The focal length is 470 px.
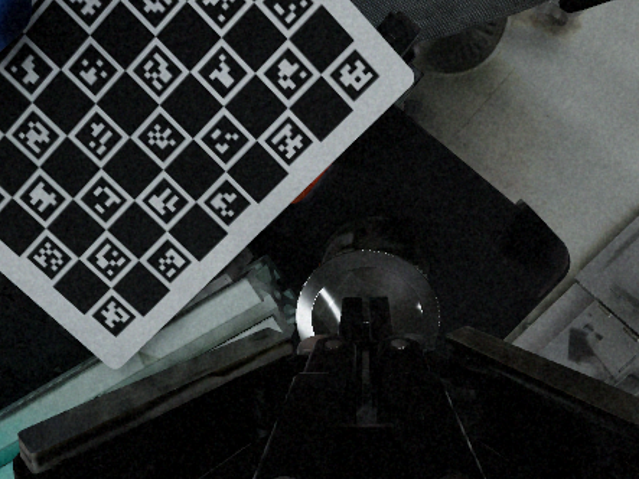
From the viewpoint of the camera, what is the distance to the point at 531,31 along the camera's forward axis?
0.910 m

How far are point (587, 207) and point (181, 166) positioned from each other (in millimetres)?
1007

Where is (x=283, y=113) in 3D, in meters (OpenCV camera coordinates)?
(-0.015, -0.056, 0.208)

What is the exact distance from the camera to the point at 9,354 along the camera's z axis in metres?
0.315

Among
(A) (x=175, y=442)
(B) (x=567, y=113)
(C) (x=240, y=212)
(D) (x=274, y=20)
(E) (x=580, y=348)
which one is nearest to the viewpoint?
(A) (x=175, y=442)

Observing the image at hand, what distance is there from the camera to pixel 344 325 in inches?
5.74

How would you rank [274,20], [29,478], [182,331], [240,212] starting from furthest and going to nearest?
[182,331]
[240,212]
[274,20]
[29,478]

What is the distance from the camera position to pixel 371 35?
19.5cm

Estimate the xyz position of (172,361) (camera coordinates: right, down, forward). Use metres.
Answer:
(-0.079, 0.066, 0.266)

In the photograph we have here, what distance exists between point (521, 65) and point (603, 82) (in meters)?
0.176

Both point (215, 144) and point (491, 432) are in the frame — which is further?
point (215, 144)

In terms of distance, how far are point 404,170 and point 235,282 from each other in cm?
11.0

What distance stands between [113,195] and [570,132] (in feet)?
3.221

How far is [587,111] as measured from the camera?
932mm

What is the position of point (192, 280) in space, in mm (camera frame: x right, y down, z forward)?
(-60, 19, 232)

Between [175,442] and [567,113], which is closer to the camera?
[175,442]

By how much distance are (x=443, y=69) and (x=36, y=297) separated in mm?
902

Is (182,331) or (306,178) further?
(182,331)

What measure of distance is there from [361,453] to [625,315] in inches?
32.94

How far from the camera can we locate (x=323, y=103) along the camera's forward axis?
8.05 inches

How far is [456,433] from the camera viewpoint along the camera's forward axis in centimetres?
8.2

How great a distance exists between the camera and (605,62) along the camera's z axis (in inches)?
35.58

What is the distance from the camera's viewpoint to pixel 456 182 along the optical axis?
25.7 centimetres
